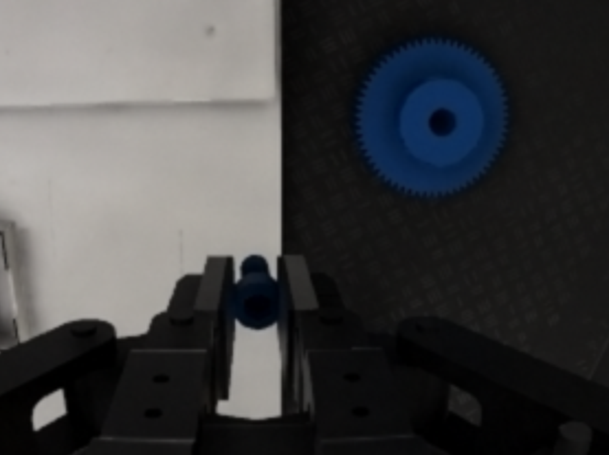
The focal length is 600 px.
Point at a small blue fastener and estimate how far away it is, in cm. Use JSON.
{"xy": [262, 311], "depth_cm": 15.2}
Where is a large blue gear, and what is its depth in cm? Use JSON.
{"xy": [403, 71], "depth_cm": 22.2}
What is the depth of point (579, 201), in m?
0.244
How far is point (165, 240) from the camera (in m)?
0.238
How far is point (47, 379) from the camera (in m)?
0.092
